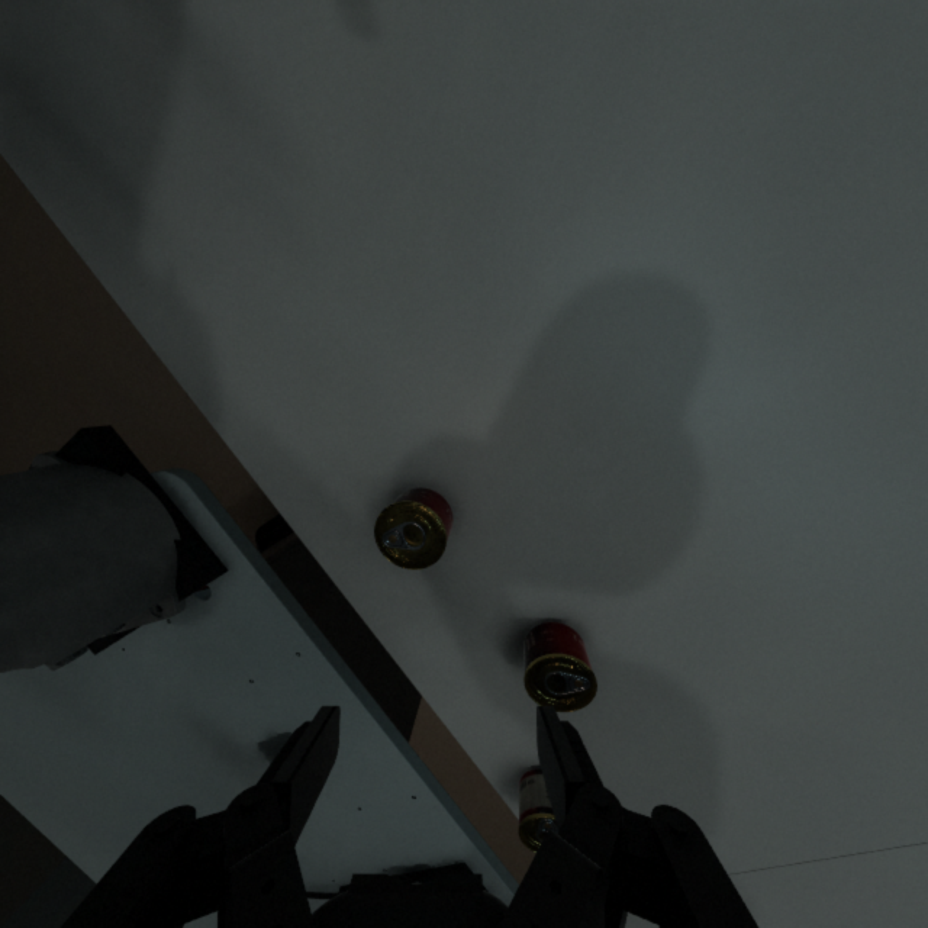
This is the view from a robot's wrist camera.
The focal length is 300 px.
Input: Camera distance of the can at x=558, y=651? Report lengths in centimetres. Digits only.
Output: 22.4
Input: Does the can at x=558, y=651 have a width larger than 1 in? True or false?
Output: true
